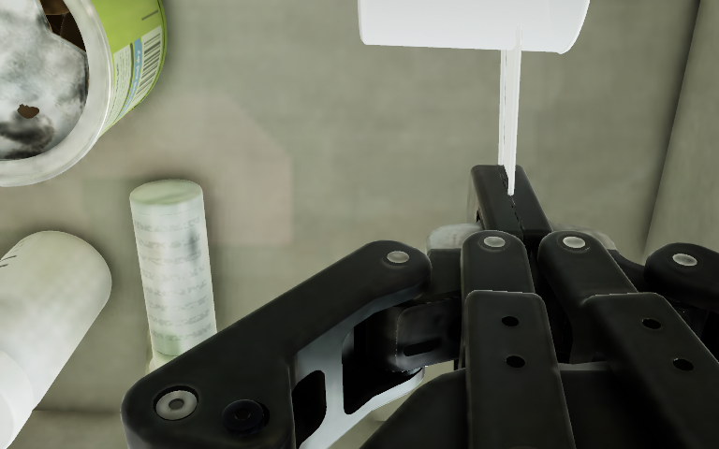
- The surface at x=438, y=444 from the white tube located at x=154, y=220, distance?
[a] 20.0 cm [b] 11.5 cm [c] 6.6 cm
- a
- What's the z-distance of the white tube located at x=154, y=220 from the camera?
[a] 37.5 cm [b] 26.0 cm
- b
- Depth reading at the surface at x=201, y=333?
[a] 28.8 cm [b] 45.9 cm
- a
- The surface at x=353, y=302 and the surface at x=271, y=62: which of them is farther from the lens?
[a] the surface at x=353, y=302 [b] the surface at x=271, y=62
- b
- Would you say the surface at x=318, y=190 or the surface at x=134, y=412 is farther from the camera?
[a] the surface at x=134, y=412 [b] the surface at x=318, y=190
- b
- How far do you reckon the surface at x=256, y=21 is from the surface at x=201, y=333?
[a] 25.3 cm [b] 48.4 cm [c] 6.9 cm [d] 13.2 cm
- d
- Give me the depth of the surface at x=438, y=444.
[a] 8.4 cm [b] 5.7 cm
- a
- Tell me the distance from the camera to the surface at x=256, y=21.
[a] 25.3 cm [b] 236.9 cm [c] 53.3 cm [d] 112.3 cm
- a
